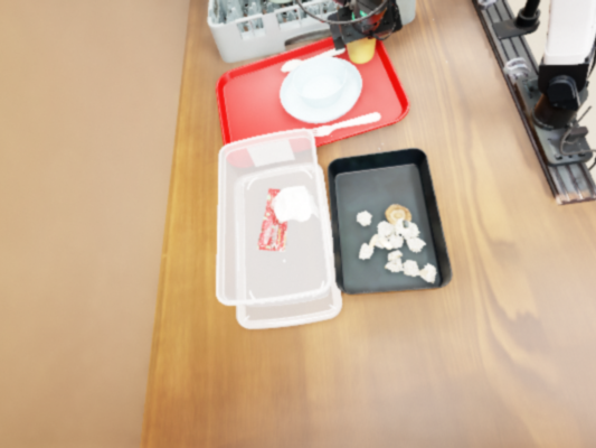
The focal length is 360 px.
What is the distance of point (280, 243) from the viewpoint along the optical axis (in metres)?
0.689

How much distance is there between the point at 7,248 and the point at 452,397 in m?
0.635

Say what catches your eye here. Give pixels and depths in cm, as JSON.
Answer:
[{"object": "white crumpled napkin", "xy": [301, 199], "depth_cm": 67.7}, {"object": "black rectangular container", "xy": [398, 184], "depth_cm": 70.3}, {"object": "red wrapper", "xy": [273, 194], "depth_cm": 72.9}, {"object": "light blue bowl", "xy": [323, 77], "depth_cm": 84.2}, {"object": "clear plastic bin", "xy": [278, 286], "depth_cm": 66.1}, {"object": "white fork", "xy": [366, 119], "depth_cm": 77.2}]

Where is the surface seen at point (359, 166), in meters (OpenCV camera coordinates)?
(0.123, -0.115, 0.721)

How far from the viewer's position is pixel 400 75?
32.08 inches

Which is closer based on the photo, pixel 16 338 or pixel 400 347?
pixel 16 338

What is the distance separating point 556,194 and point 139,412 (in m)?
0.813

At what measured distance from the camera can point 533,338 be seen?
55.5cm

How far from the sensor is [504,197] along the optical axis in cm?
65.4

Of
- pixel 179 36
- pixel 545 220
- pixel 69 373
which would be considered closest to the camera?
pixel 69 373

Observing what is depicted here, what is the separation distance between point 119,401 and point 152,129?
532 mm

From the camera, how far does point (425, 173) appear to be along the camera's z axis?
67.4cm

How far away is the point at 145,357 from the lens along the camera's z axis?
65.3 centimetres

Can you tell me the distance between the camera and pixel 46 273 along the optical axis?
18.72 inches

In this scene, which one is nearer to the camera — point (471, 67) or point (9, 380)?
point (9, 380)

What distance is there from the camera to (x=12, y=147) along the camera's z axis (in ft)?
1.488

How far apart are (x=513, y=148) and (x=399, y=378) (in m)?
0.476

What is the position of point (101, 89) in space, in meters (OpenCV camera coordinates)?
(-0.348, -0.238, 0.636)
